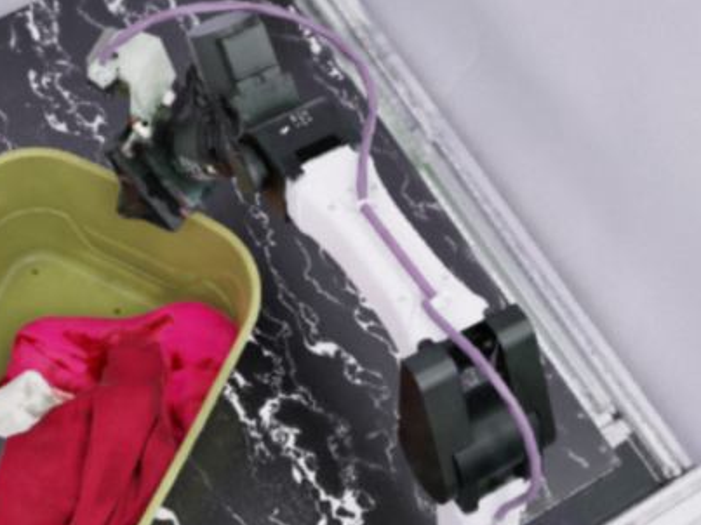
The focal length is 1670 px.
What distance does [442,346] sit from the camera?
1.10m

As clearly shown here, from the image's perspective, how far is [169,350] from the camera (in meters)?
1.46

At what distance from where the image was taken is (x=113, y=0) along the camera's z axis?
170.8 cm

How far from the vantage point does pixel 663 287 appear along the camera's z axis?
5.102ft

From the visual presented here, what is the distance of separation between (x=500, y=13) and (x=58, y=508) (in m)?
0.62

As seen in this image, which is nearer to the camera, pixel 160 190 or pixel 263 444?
pixel 160 190

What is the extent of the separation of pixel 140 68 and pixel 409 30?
52.4 centimetres

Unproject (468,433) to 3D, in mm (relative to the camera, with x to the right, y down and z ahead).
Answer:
(79, 115, 1120)

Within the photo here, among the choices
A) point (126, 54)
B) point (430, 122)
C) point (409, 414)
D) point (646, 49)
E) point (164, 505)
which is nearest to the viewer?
point (409, 414)

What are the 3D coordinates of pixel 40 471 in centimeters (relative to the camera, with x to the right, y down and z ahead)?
(-24.5, 16.6, 131.6)

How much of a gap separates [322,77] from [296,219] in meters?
0.51

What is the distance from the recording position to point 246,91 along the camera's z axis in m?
1.25

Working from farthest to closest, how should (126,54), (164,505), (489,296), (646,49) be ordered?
(489,296), (164,505), (646,49), (126,54)

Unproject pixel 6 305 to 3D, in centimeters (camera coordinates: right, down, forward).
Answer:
(-32.1, 4.0, 155.3)

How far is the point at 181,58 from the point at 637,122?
48.7 centimetres

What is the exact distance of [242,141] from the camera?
1246mm

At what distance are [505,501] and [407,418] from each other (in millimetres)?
111

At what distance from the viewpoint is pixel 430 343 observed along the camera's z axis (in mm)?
1105

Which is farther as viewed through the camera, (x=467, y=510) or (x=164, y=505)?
(x=164, y=505)

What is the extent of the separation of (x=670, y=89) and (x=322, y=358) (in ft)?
1.36

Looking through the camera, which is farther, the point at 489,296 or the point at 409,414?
the point at 489,296

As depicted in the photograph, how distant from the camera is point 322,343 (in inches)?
62.21

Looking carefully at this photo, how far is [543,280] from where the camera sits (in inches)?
65.97
